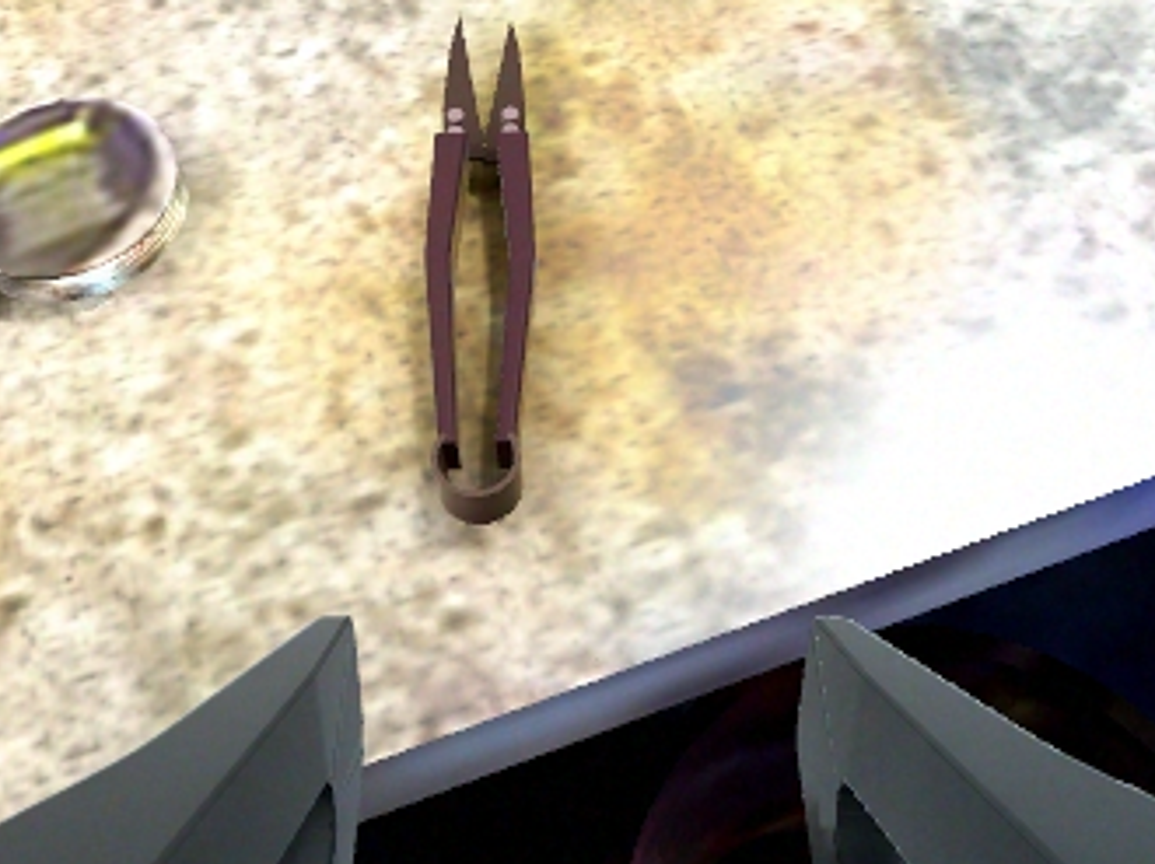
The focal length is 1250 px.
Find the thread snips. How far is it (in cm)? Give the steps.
Location: (453, 169)
Endpoints: (424, 271), (535, 267)
Apparent size = sqrt((535 - 424)**2 + (271 - 267)**2) = 111 px
Physical size ~ 1.8 cm
Distance = focal length * physical size / apparent size = 1250 * 1.8 / 111 = 20.3 cm
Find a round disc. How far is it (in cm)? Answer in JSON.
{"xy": [96, 208], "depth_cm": 21.8}
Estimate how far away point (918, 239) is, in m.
0.221
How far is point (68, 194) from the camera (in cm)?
22.0
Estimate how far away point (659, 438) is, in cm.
20.5
